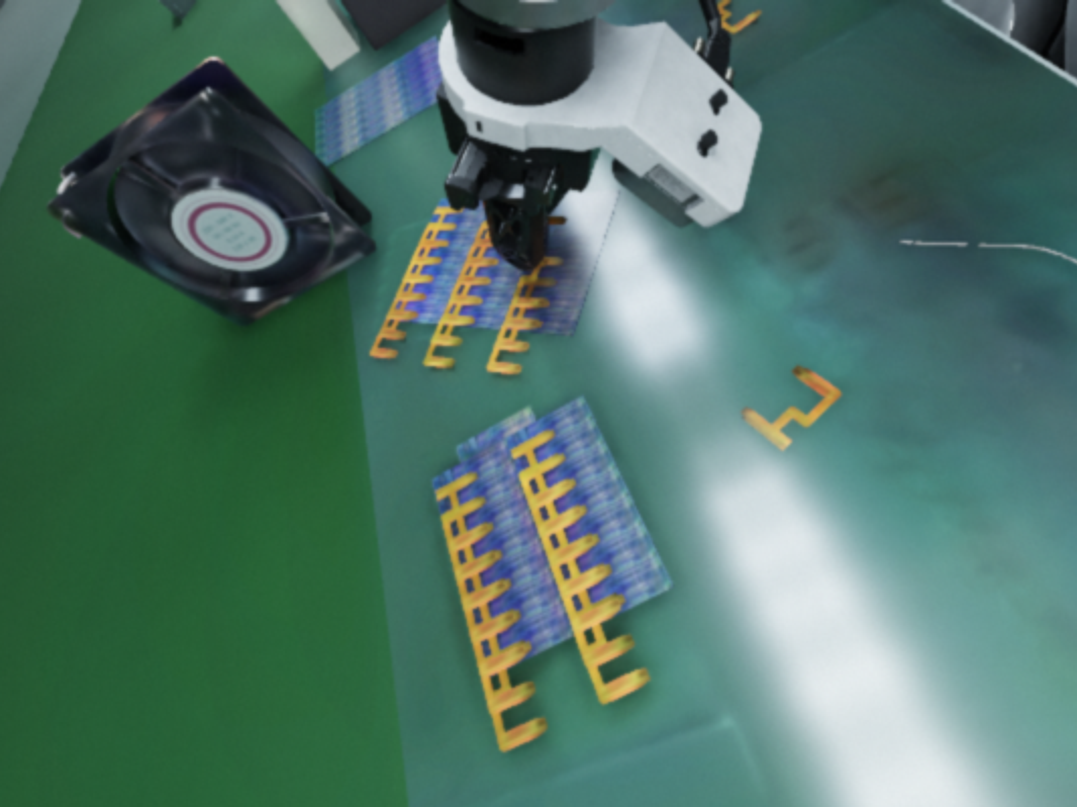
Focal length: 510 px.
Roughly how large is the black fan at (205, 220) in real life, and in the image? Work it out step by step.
Physical span: about 13.0 cm
Edges: (151, 274), (294, 134)
Span in the image = sqrt((294 - 151)^2 + (274 - 134)^2) = 200 px
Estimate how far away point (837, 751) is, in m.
0.17
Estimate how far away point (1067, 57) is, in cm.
30.9
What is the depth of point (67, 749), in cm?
28.0
